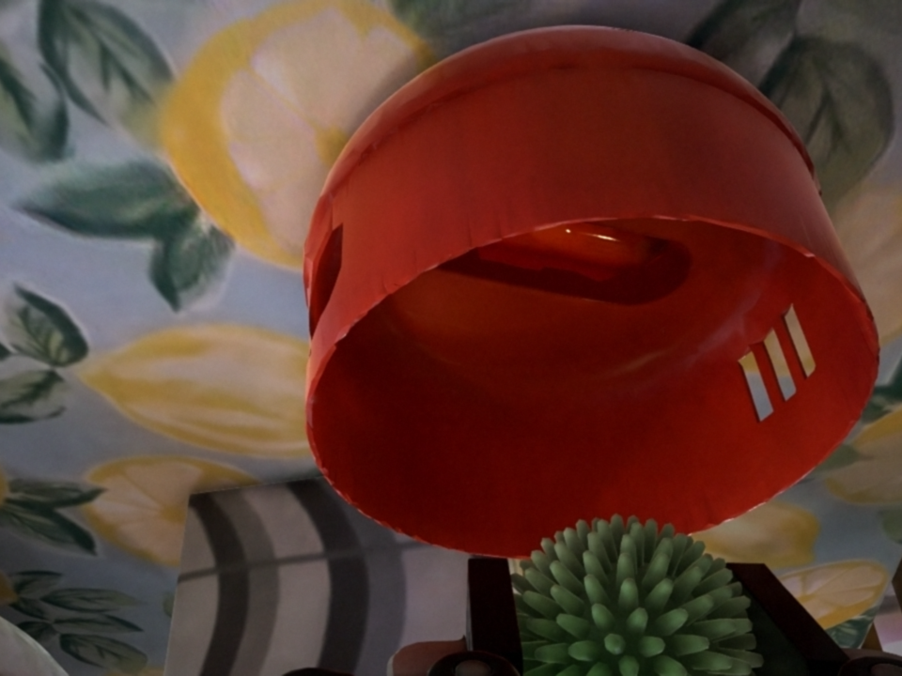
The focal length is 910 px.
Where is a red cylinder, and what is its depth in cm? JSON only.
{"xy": [536, 310], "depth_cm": 24.1}
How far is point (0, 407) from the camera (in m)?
0.296
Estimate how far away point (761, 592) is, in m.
0.146
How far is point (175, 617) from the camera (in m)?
0.305
